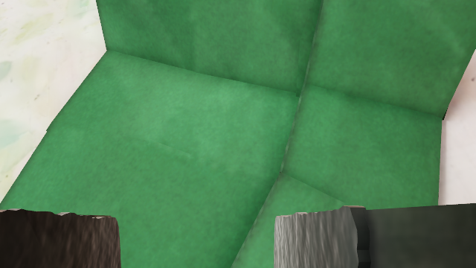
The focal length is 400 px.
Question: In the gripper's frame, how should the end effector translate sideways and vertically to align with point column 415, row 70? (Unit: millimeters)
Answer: Shift 103 millimeters to the right and 35 millimeters up.

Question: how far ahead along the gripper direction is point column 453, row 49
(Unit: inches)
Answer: 5.3 inches or so.

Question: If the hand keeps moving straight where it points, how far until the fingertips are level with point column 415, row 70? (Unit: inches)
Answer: 5.7 inches.

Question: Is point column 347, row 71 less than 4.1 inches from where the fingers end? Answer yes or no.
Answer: No

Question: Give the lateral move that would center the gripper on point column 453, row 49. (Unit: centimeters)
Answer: Should be 11.8 centimeters to the right.

